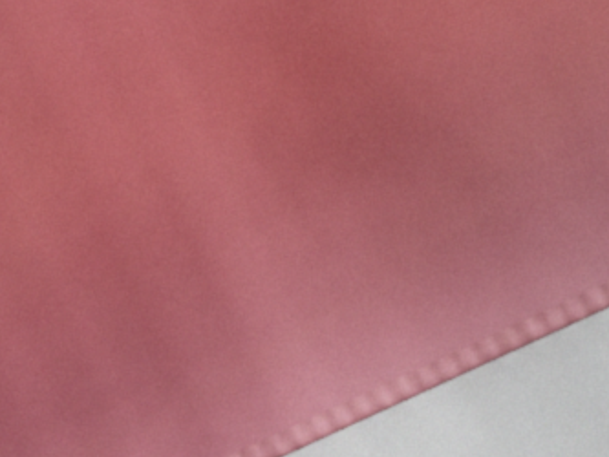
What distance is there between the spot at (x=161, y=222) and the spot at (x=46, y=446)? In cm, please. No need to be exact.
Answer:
roughly 3 centimeters
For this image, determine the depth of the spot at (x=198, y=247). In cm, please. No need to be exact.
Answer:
roughly 15 centimeters
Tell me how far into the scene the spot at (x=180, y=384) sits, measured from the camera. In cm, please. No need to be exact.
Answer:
roughly 15 centimeters
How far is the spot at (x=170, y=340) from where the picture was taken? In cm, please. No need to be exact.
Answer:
roughly 15 centimeters
